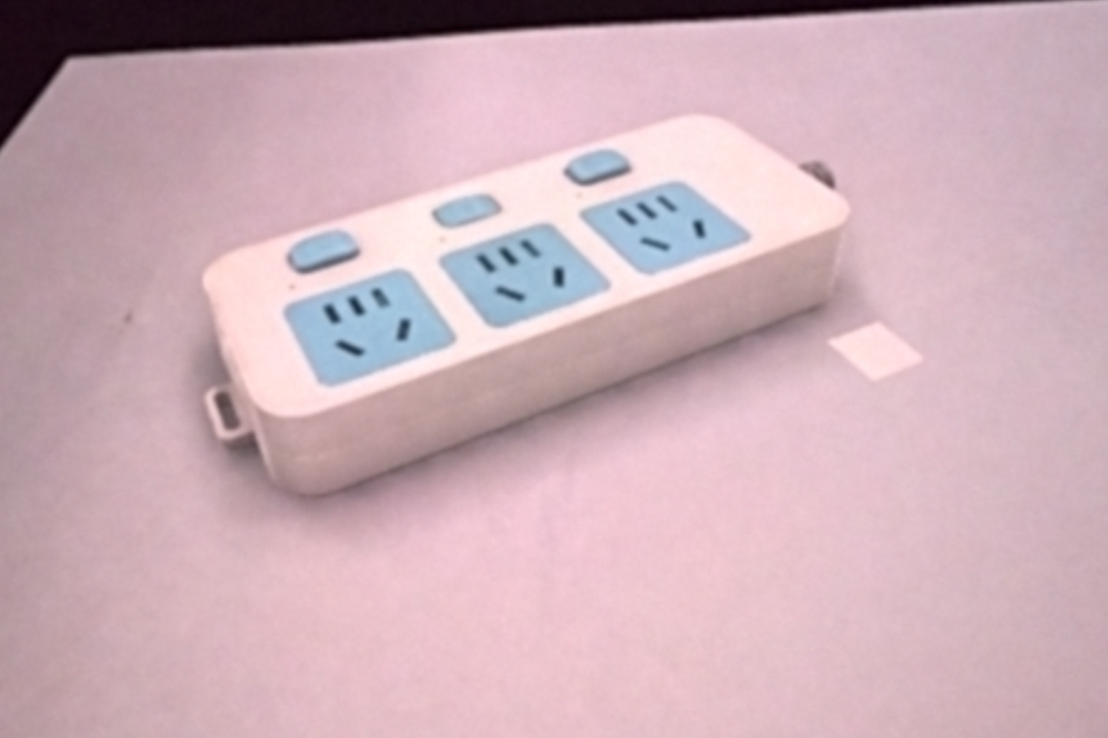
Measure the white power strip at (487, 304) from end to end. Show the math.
Physical size ≈ 17.6 cm
Edges: (204, 399), (831, 189)
Size in the image = √((831 − 204)² + (399 − 189)²) = 661 px
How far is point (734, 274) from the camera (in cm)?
23.9
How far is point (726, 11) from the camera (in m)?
1.292
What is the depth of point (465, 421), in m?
0.228
